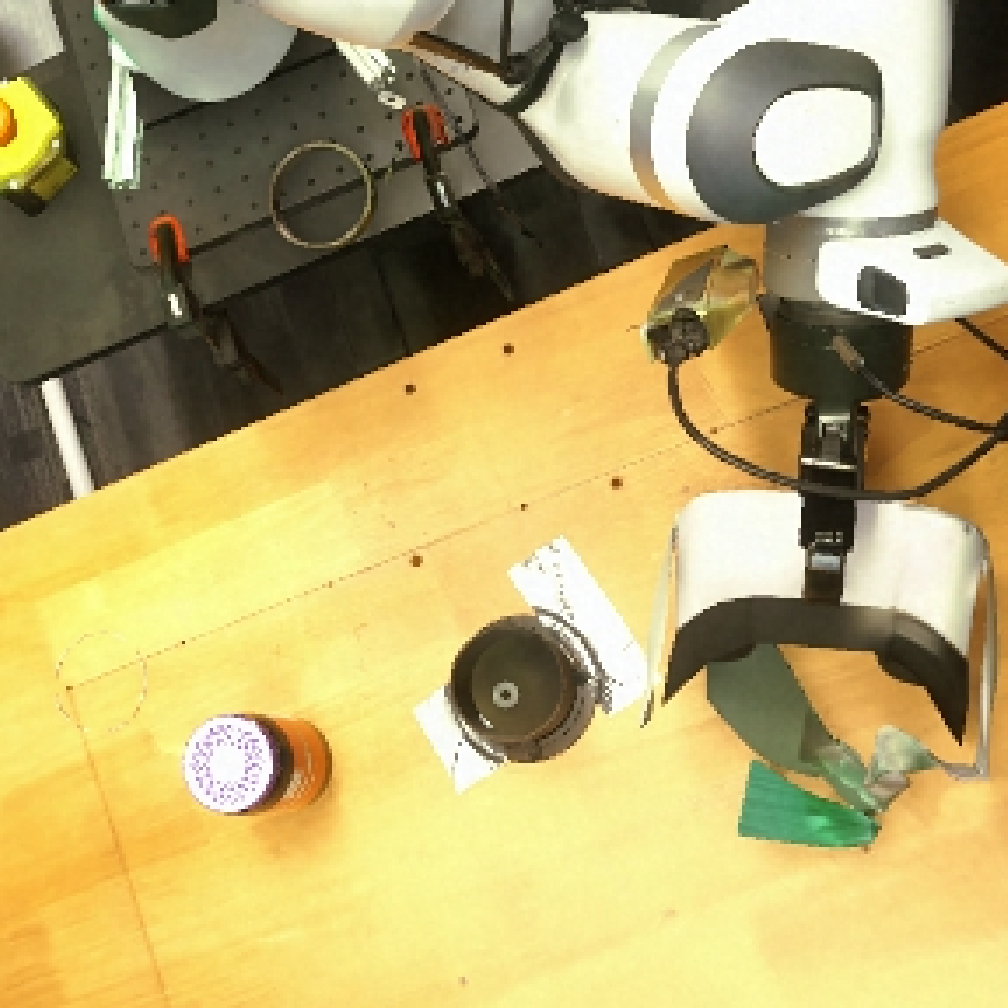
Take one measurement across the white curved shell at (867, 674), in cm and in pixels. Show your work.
True size ≈ 19.6 cm
Opposite edges: (647, 656), (997, 685)
Apparent size = √((997 − 647)² + (685 − 656)²) = 351 px
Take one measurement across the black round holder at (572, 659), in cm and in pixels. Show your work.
True size ≈ 16.4 cm
Opposite edges: (428, 738), (611, 608)
Apparent size = √((611 − 428)² + (738 − 608)²) = 224 px
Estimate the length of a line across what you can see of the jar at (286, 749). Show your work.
True size ≈ 6.8 cm
Opposite edges: (284, 811), (288, 714)
Apparent size = √((288 − 284)² + (811 − 714)²) = 97 px
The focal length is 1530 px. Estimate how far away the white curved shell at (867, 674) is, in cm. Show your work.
Distance = focal length × true size / apparent size = 1530 × 19.6 / 351 = 85.4 cm
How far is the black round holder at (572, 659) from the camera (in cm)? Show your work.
Distance = focal length × true size / apparent size = 1530 × 16.4 / 224 = 112.0 cm
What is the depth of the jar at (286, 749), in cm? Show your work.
Distance = focal length × true size / apparent size = 1530 × 6.8 / 97 = 107.3 cm
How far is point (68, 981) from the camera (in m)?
1.174
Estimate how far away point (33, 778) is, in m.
1.210
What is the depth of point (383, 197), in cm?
121.6
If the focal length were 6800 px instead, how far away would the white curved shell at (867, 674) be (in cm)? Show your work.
Distance = focal length × true size / apparent size = 6800 × 19.6 / 351 = 379.7 cm
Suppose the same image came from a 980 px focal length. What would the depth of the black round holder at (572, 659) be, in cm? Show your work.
Distance = focal length × true size / apparent size = 980 × 16.4 / 224 = 71.7 cm
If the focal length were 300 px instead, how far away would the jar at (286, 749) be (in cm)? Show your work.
Distance = focal length × true size / apparent size = 300 × 6.8 / 97 = 21.0 cm
